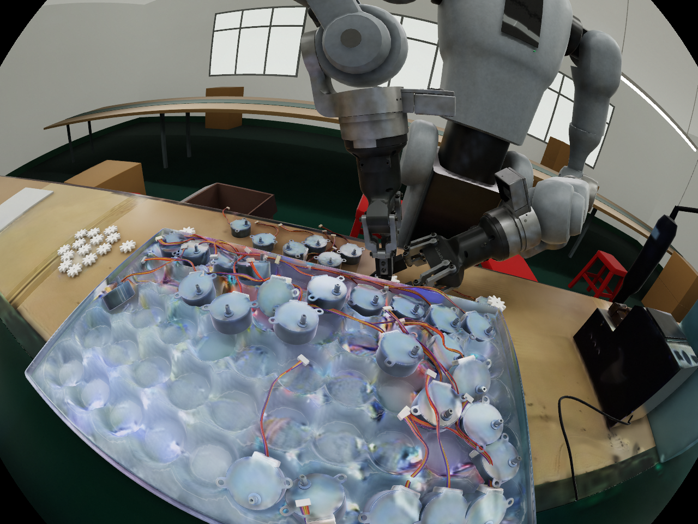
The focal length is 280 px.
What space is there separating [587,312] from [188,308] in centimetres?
72.2

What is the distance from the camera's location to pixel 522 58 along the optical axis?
29.9 cm

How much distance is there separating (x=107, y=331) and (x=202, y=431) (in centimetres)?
15.3

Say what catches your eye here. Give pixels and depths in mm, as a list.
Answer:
- grey round module (354, 256): 438 mm
- black machine (631, 375): 218 mm
- black cord (572, 470): 165 mm
- motor (236, 308): 216 mm

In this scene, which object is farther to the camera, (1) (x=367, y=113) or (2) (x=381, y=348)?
(1) (x=367, y=113)

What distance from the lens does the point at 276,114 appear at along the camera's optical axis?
179.2 centimetres

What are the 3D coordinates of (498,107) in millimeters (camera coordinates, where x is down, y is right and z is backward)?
(-263, 255, -371)

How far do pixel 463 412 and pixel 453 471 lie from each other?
0.162 feet

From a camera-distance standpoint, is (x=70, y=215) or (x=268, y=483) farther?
(x=70, y=215)

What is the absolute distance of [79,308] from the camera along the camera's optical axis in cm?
18.0

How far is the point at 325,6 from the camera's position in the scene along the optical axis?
17.1cm

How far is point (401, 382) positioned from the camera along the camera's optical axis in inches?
8.72

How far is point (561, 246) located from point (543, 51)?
33.0 centimetres

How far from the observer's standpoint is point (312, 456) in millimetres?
148

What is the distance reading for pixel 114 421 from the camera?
0.13m

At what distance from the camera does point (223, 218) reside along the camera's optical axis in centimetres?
49.9

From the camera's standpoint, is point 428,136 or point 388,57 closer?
point 388,57

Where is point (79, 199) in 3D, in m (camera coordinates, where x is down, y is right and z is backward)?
(-0.170, -0.736, -0.480)
